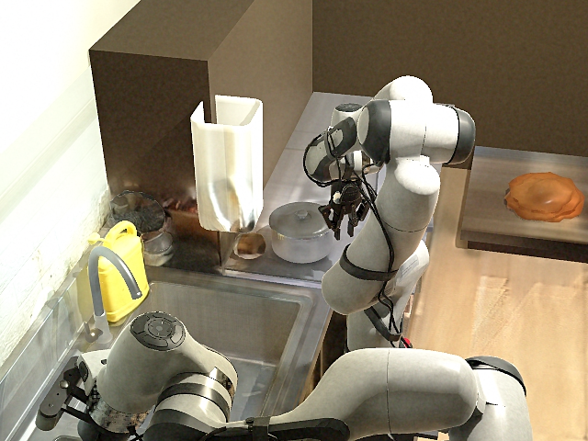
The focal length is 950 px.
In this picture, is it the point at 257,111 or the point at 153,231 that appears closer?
the point at 257,111

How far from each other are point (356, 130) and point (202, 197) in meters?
0.501

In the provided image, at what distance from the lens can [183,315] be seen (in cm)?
250.4

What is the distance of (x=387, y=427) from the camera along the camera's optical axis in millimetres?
1199

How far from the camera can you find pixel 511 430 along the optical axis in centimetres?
120.2

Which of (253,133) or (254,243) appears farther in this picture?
(254,243)

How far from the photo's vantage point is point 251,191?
7.335 feet

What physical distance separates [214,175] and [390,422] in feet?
3.698

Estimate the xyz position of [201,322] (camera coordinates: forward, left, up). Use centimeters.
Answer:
(250.2, 24.4, -27.1)

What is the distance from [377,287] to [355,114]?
359 mm

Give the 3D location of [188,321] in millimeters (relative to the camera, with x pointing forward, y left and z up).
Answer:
(2510, 279, -267)

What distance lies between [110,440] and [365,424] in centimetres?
37.0

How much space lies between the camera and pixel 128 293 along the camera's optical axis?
7.577 ft

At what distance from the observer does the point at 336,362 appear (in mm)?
1226

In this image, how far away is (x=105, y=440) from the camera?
1.315 meters

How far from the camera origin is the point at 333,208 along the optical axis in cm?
228.5

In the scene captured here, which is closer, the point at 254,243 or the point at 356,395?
the point at 356,395
